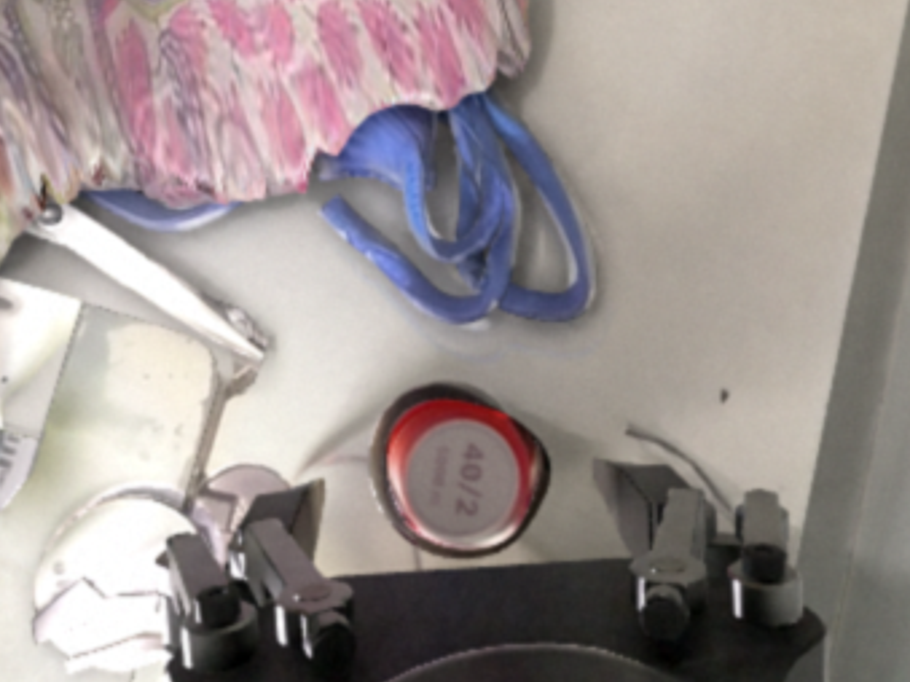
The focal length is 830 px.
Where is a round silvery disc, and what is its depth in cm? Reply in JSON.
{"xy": [132, 543], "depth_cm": 31.2}
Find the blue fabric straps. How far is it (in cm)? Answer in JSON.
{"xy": [487, 216], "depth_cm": 32.3}
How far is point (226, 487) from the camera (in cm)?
32.3
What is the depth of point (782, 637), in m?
0.113
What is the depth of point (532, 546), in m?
0.324
